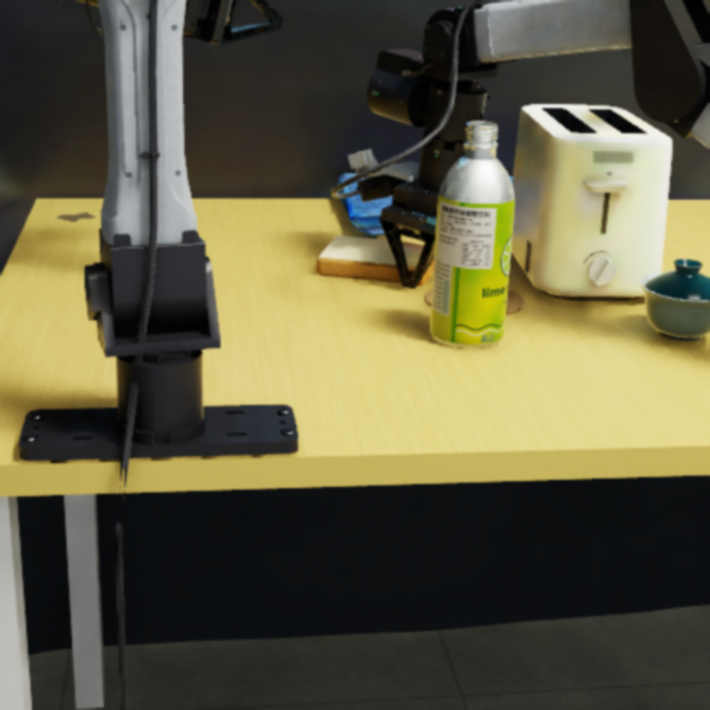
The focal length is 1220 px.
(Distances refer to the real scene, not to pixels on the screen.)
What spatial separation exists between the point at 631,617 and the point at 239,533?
703 mm

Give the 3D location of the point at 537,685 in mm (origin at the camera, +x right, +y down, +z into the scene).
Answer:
(283, 514, 1895)

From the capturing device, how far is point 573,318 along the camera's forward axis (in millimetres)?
1205

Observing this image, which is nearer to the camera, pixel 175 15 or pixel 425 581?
pixel 175 15

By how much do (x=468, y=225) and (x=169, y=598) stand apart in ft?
3.496

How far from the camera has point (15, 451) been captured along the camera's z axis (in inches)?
34.63

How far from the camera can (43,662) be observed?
1.909m

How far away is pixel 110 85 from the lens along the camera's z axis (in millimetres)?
825

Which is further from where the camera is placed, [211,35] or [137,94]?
[211,35]

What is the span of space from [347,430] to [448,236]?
23.7 cm

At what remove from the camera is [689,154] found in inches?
68.62

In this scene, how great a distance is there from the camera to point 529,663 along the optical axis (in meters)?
1.950

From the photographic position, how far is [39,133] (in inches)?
60.69

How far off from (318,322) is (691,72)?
40.5cm

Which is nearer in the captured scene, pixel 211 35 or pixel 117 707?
pixel 211 35

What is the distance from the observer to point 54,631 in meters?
1.917

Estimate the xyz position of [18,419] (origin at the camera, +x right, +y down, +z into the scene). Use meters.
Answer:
(-0.257, 0.049, 0.932)
